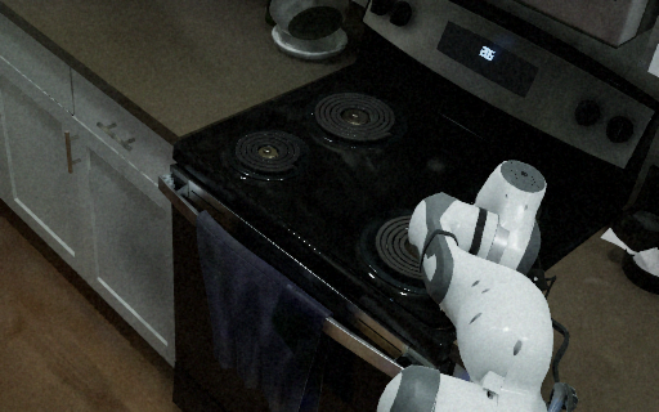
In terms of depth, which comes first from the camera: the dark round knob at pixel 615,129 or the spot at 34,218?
dark round knob at pixel 615,129

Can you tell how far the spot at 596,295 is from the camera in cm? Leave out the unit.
166

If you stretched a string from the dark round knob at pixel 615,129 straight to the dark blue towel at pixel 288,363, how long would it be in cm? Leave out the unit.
80

